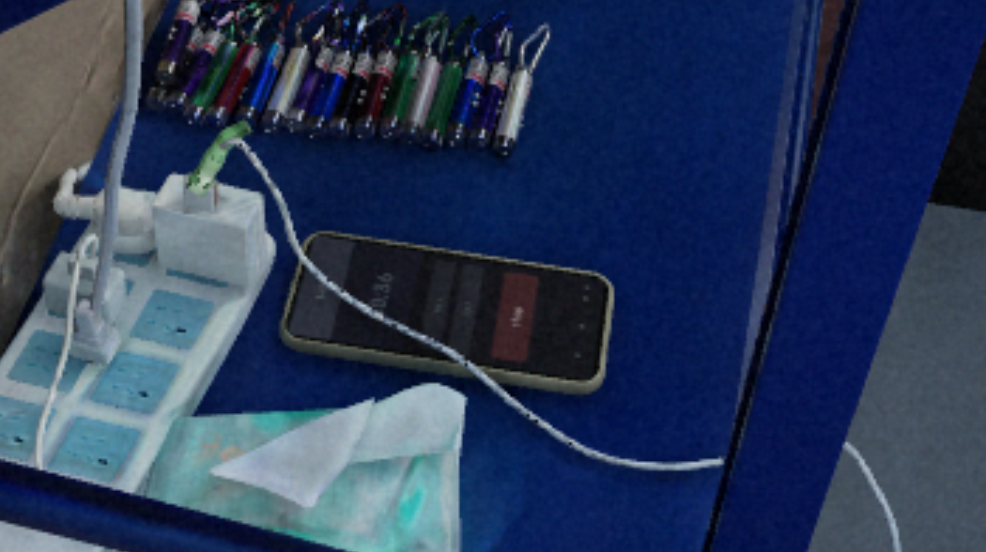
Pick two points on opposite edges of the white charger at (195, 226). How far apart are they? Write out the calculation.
Physical size ~ 5.9 cm
Opposite edges: (152, 217), (266, 242)
Size in pixels = sqrt((266 - 152)**2 + (242 - 217)**2) = 117 px
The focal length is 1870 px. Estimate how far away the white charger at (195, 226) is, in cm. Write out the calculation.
Depth = focal length * physical size / size in pixels = 1870 * 5.9 / 117 = 94.3 cm
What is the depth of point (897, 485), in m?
1.443
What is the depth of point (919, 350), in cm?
153.2
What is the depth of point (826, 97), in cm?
51.1
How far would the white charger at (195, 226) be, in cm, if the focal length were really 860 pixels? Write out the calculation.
Depth = focal length * physical size / size in pixels = 860 * 5.9 / 117 = 43.4 cm
